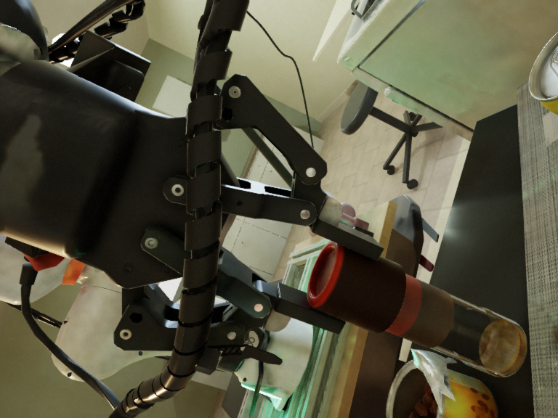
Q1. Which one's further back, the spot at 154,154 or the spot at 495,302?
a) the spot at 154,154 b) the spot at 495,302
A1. b) the spot at 495,302

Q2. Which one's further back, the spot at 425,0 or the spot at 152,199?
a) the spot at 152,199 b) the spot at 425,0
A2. b) the spot at 425,0

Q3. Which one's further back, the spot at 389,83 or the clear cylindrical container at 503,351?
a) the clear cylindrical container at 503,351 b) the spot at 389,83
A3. b) the spot at 389,83

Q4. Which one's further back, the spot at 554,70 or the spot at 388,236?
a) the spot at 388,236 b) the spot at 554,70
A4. a) the spot at 388,236

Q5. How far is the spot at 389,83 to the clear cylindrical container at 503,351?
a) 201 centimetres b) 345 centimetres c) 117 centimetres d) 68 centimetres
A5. d) 68 centimetres

